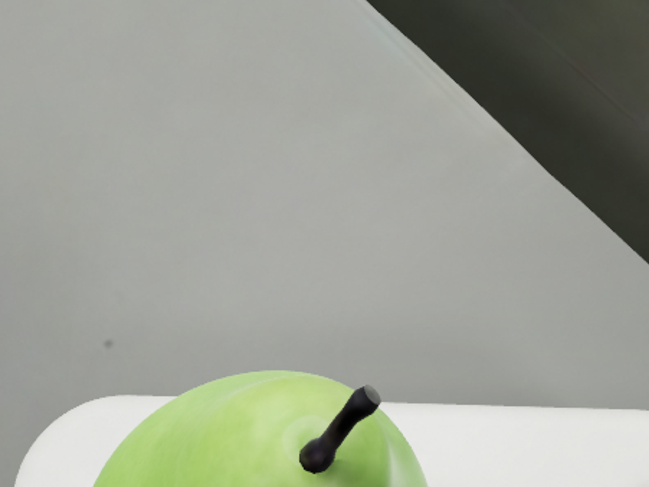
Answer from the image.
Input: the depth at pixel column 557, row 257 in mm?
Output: 474
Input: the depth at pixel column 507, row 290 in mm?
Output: 462
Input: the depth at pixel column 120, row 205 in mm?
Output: 476
